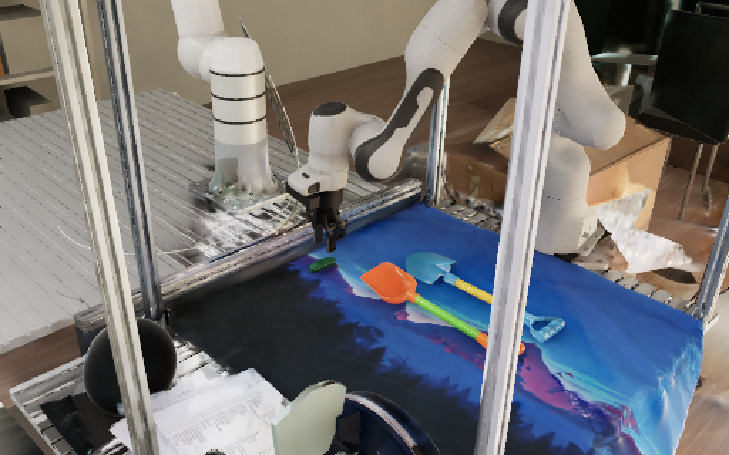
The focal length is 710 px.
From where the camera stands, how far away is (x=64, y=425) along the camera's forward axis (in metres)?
1.20

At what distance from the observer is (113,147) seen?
2.14m

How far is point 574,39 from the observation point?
1456mm

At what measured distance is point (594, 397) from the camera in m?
1.30

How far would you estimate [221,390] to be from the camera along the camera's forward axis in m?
1.27

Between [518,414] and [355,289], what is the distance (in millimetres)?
492

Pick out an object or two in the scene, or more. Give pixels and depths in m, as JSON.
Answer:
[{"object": "orange-green shovel", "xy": [395, 286], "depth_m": 1.591}, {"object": "loose printed sheet", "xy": [195, 383], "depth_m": 1.282}, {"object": "blue-yellow shovel", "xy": [416, 266], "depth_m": 1.668}]

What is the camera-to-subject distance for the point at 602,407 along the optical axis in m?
1.28

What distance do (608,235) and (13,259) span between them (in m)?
1.41

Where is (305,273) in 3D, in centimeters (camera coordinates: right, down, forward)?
(-13.8, 10.8, 165.8)

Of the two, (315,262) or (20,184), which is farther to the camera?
(20,184)

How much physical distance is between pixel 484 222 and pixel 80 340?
1.05 m

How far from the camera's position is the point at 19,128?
2.24 meters

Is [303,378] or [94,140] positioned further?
[303,378]

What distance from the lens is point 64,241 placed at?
1625 mm

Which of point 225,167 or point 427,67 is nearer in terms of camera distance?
point 427,67

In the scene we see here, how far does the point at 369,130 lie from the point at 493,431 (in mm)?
728

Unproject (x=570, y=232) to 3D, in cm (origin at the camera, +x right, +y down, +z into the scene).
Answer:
(49.3, 1.2, 170.3)
